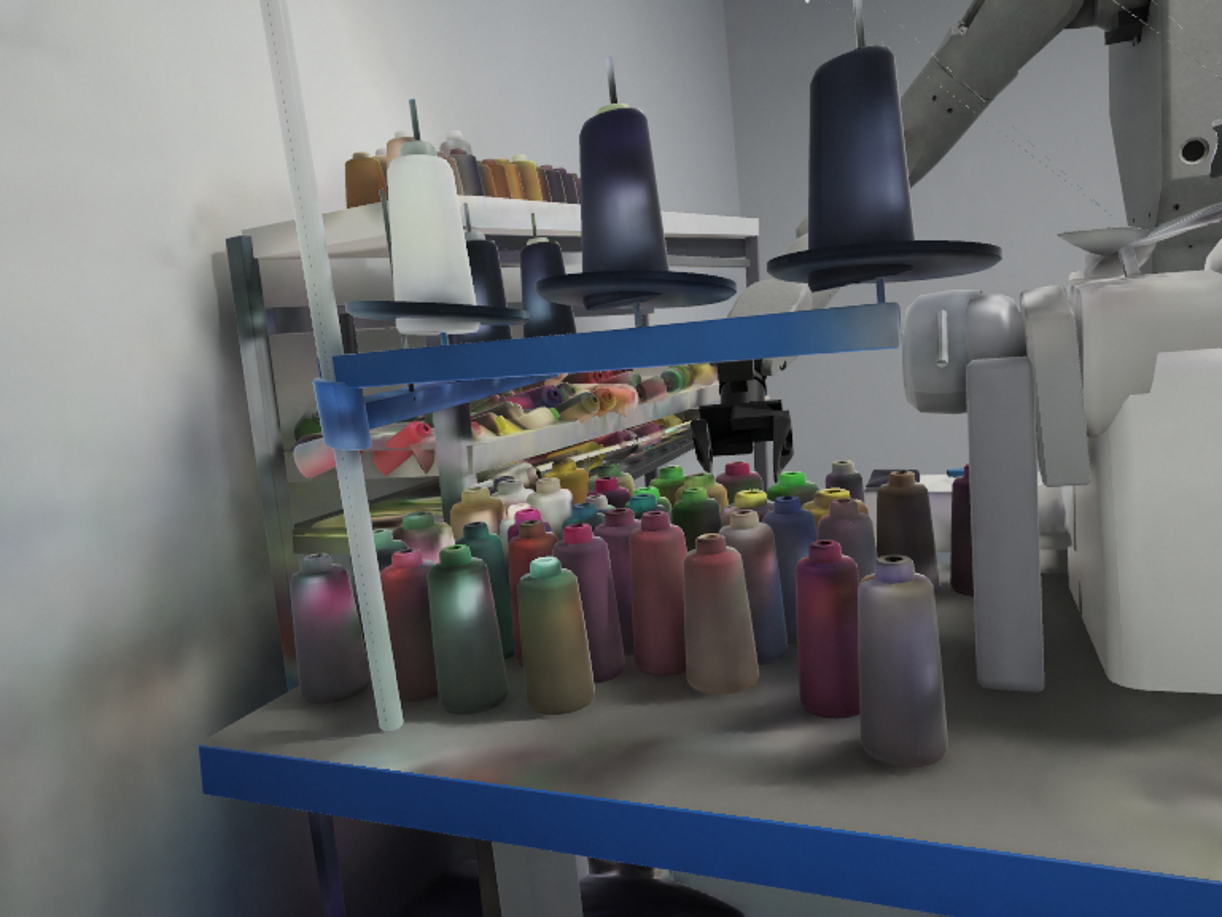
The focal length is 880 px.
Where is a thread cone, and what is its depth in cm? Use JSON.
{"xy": [890, 610], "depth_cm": 55.8}
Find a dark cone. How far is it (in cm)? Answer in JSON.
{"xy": [850, 105], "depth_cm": 45.5}
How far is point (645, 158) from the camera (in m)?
0.53
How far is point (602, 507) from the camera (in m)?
0.93
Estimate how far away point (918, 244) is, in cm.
42.0
